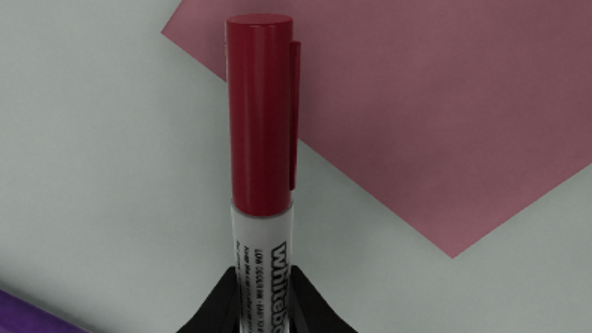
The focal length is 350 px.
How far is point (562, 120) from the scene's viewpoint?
11.1cm

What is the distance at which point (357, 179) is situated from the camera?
11.5cm

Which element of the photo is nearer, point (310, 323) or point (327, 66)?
point (310, 323)

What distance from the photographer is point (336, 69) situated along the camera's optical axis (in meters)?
0.096

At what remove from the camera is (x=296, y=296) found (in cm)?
8.9

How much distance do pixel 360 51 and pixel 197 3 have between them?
4.4 cm

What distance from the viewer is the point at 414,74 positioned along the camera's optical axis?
0.325ft

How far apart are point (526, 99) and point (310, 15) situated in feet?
0.217

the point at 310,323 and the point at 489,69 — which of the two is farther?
the point at 489,69

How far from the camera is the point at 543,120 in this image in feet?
0.362

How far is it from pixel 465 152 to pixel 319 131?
0.149 ft

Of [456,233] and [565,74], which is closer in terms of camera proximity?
[565,74]

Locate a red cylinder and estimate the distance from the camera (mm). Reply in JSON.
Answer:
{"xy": [258, 108], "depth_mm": 71}

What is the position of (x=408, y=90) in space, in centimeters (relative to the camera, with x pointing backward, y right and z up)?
(-10.1, 3.1, 2.1)

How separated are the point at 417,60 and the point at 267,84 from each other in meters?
0.049

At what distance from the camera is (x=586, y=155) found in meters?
0.118

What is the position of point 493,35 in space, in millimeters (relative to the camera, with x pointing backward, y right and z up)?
(-96, 50, 34)

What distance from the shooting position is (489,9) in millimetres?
93
